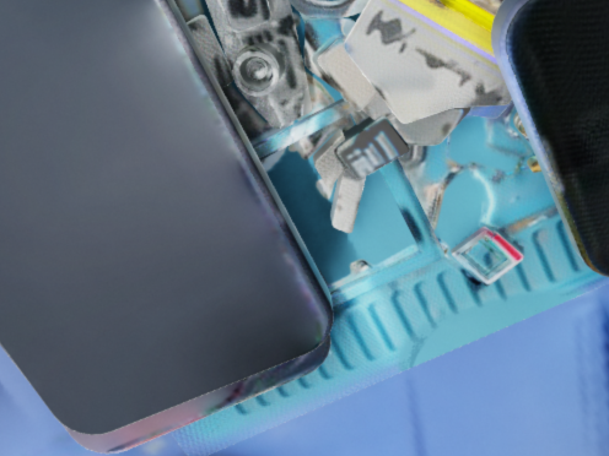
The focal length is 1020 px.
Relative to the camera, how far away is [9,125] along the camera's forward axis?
0.20 m

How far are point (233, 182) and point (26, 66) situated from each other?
48 millimetres

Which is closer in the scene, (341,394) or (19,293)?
(19,293)

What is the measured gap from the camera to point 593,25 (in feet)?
0.70

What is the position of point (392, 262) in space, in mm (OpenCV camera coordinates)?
(22, 9, 257)

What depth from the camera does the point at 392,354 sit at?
26.9 cm

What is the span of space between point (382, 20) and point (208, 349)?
0.08 metres

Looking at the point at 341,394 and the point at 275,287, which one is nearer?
the point at 275,287

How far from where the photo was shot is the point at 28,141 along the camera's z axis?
207 mm

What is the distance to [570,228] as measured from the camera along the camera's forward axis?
0.766ft

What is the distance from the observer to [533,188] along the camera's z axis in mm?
251

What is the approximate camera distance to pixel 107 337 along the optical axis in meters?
0.23

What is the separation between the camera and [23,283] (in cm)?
22.3

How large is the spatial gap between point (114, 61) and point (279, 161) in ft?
0.18

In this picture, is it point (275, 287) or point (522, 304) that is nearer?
point (275, 287)

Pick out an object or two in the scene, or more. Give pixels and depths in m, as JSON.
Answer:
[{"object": "off-white flat fragment", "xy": [398, 45], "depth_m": 0.222}]

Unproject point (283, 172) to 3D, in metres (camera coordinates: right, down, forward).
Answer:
(-0.005, -0.013, 0.243)

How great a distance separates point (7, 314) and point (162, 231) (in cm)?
4.2
